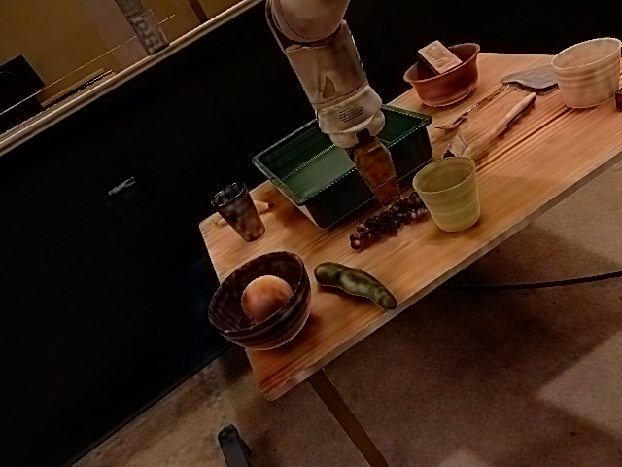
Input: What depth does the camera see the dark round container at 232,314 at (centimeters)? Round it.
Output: 64
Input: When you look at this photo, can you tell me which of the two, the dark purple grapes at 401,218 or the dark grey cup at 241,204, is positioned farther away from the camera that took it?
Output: dark grey cup
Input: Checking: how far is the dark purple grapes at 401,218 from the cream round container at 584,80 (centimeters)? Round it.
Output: 34
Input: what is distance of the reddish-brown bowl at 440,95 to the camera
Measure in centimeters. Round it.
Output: 92
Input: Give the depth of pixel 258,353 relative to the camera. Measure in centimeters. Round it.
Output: 61
